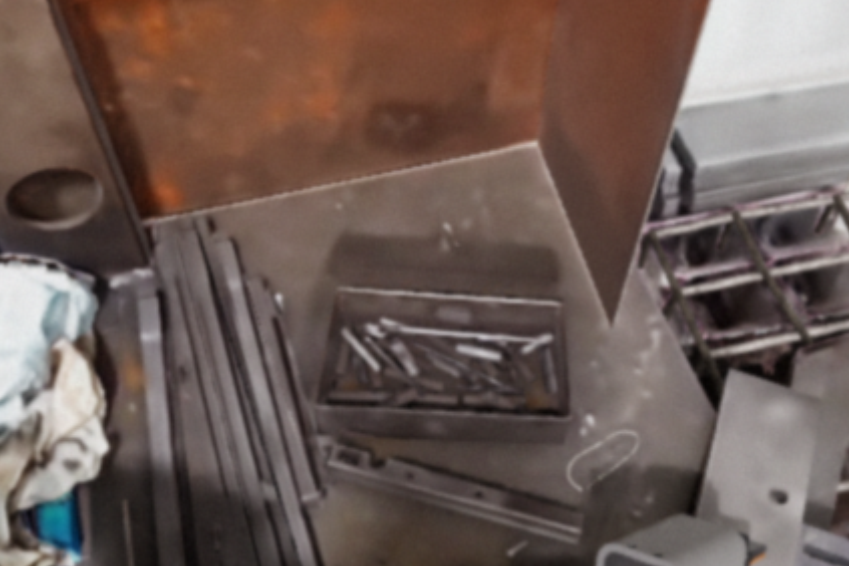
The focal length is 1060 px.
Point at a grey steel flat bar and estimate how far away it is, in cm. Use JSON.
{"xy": [516, 512], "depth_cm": 71.9}
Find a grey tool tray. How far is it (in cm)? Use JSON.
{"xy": [468, 318], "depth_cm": 80.2}
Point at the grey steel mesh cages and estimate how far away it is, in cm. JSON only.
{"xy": [687, 312], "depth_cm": 98.1}
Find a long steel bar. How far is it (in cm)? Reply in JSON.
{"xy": [251, 454], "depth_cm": 75.9}
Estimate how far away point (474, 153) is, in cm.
90.8
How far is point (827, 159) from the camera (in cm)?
105.2
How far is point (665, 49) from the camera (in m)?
0.622
